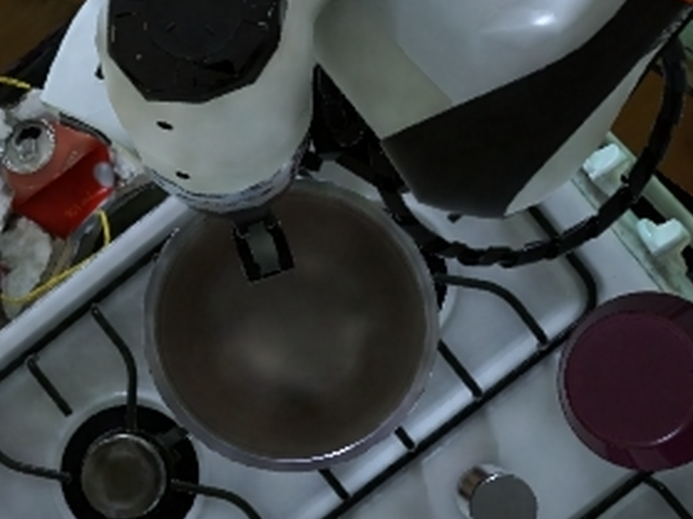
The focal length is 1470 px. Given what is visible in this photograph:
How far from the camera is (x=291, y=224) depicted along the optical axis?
3.133ft

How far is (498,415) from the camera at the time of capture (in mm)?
1040

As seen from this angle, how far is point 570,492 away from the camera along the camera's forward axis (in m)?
1.039

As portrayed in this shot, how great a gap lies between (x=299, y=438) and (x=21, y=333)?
0.233 m

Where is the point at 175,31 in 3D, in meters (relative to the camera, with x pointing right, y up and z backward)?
(-0.064, 0.086, -0.553)

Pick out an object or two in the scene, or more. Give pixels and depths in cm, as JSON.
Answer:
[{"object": "purple bowl", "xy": [656, 356], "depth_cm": 104.2}, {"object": "stove grate", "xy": [58, 329], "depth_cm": 103.2}]

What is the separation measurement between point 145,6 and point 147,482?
1.801ft

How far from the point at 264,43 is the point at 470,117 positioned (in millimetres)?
88

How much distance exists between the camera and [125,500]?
103.7cm

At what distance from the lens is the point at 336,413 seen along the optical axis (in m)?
0.950

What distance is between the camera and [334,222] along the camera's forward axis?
3.097 feet

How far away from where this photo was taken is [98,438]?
3.639 feet

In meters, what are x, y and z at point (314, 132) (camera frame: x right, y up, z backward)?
(-0.016, 0.062, -0.726)

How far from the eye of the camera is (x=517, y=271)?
3.514 ft
